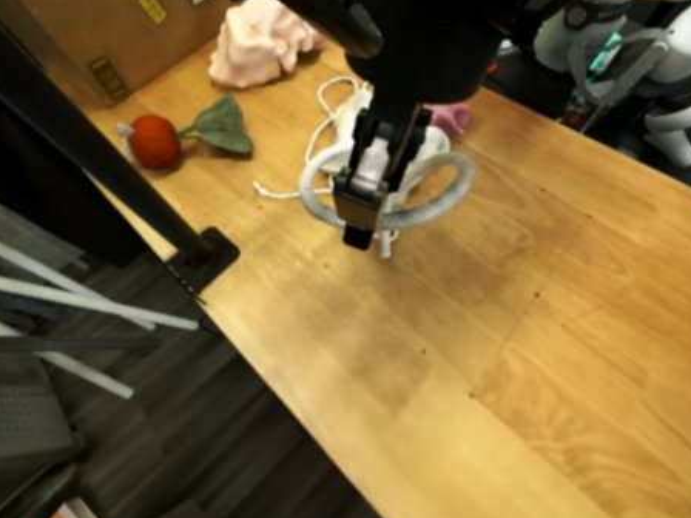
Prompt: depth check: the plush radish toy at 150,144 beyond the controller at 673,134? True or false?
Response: False

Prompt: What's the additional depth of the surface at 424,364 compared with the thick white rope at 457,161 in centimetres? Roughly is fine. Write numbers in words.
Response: Thirteen centimetres

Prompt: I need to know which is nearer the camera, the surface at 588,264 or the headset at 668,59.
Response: The surface at 588,264

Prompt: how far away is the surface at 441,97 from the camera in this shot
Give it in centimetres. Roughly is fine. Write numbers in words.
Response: Fourteen centimetres

